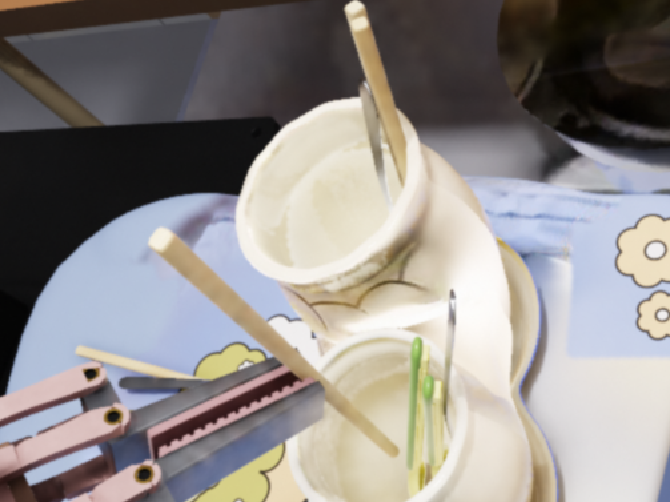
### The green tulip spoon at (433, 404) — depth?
Around 37.5 cm.

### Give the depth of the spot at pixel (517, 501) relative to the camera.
Around 41.5 cm.

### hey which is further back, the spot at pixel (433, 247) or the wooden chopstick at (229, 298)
The spot at pixel (433, 247).

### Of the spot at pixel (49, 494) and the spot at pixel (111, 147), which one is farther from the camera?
The spot at pixel (111, 147).

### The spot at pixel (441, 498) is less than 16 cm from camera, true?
No.

